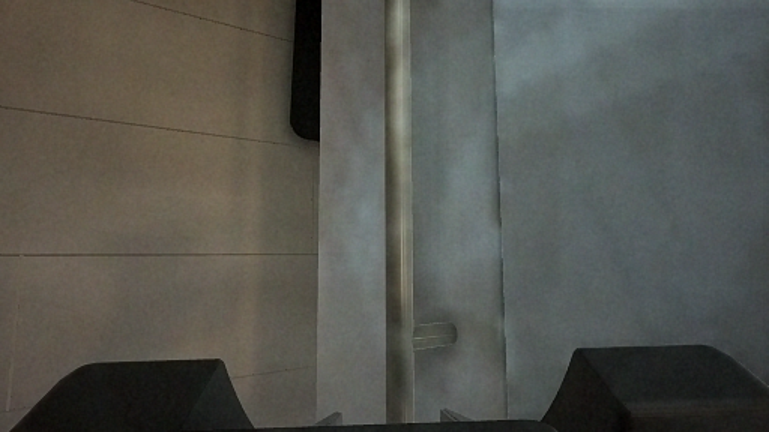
In this picture, the point at <416, 300> is left of the gripper or right? Pretty sure it's right.
how far should the hand go to the side and up or down to be in front of the point at <460, 65> Move 0.035 m right and 0.126 m up to align with the point at <460, 65>.
What is the distance that the fingertips are from the point at <428, 219>? Roughly 0.096 m.
How far should I advance the hand so its fingertips are level with the point at <416, 300>? 0.068 m forward.
